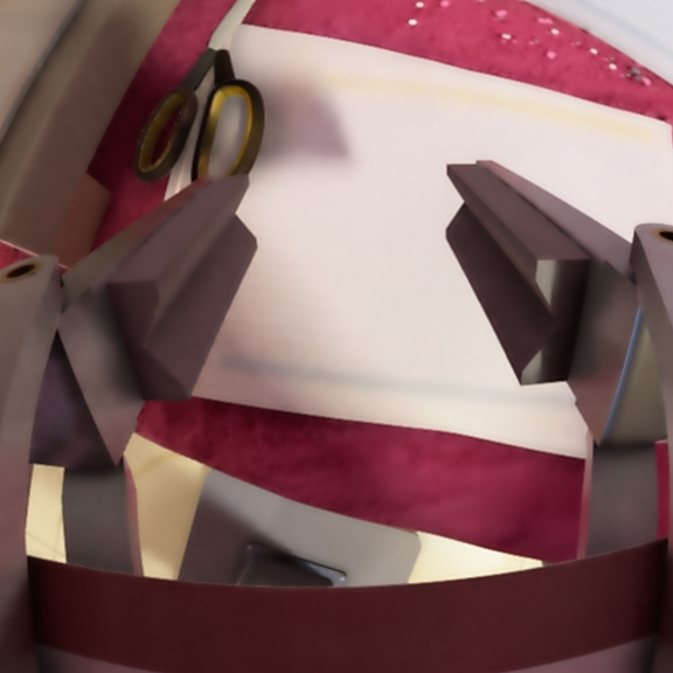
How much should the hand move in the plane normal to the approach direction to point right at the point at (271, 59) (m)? Go 0.036 meters to the left and 0.040 meters up.
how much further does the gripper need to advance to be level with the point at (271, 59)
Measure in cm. 11.2 centimeters forward.
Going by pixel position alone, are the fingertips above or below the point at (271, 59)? The fingertips appear below the point at (271, 59) in the image.
